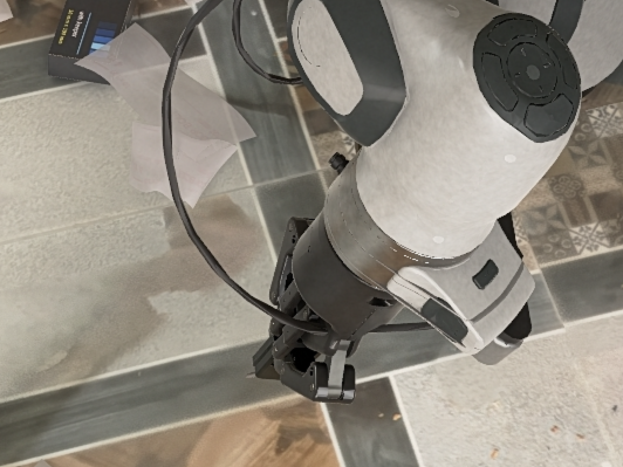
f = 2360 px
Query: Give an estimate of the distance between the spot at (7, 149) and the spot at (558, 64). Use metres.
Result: 0.58
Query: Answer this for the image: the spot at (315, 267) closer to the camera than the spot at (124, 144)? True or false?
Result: True
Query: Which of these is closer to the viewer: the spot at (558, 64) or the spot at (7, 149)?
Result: spot at (558, 64)
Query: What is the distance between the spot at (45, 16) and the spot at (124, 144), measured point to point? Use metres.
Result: 0.14
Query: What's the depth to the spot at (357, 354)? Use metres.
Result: 1.62
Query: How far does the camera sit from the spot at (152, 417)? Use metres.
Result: 1.59
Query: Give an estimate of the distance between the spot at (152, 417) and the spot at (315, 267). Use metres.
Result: 0.25
